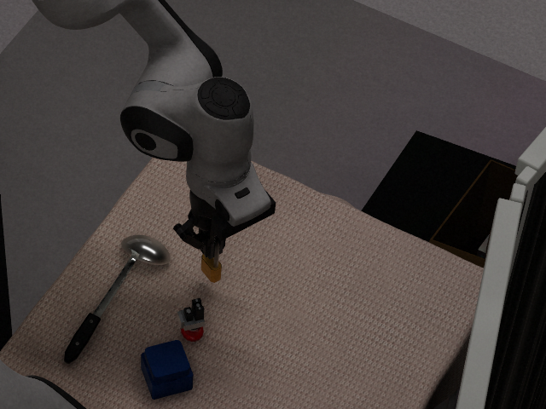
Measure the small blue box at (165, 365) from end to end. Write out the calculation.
Actual size ≈ 7.5 cm
Edges: (159, 344), (173, 394)
Size in the image = √((173 - 159)² + (394 - 344)²) = 52 px
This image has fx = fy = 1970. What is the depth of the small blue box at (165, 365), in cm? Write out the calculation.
Distance = focal length · actual size / size in the image = 1970 · 7.5 / 52 = 284.1 cm
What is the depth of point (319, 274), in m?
2.97
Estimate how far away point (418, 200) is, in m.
4.02
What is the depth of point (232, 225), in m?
2.68
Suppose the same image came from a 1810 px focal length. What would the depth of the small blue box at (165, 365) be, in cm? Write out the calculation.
Distance = focal length · actual size / size in the image = 1810 · 7.5 / 52 = 261.1 cm
